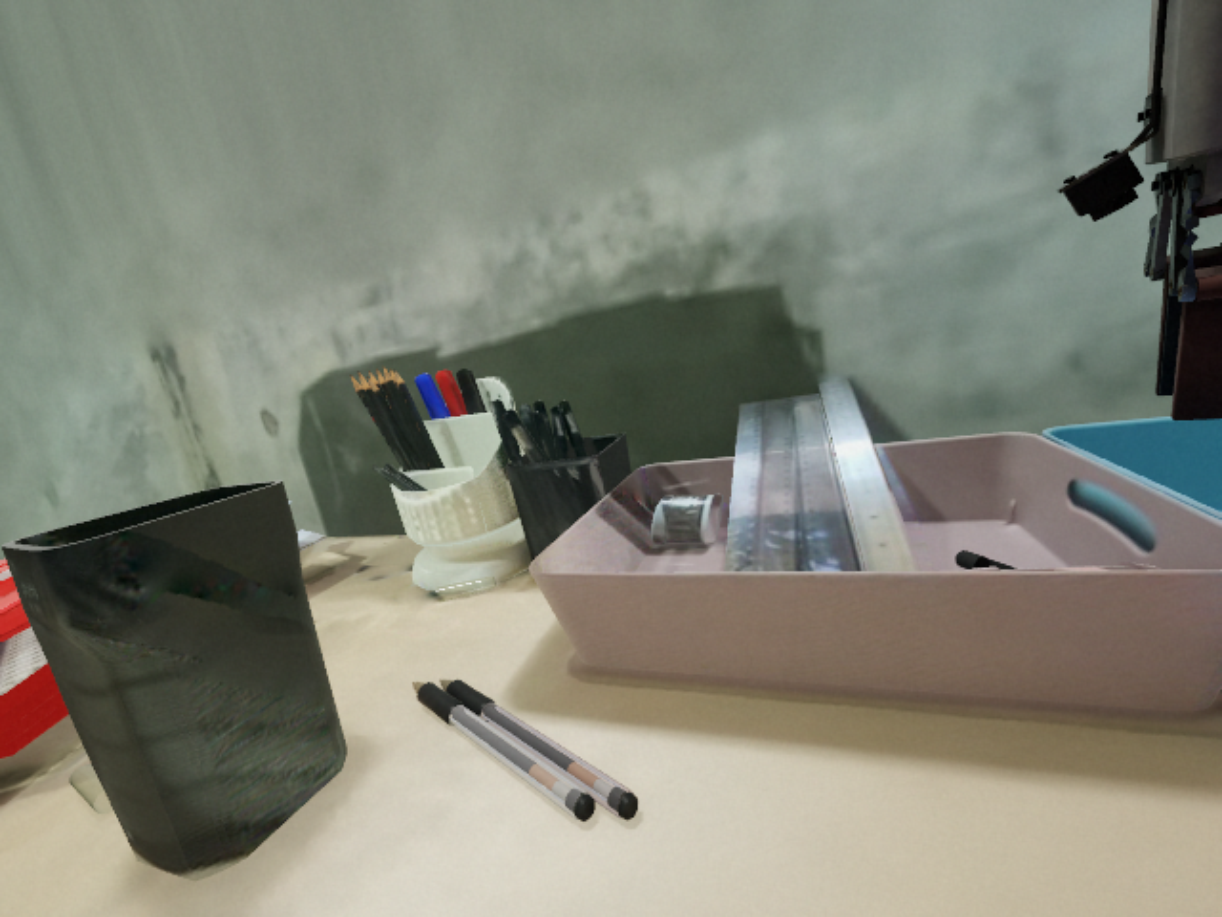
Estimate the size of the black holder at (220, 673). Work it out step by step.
Actual size ≈ 16.1 cm
Edges: (140, 506), (237, 863)
Size in the image = √((237 - 140)² + (863 - 506)²) = 370 px
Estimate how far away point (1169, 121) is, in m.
0.21
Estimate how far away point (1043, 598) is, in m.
0.18
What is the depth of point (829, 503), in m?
0.34
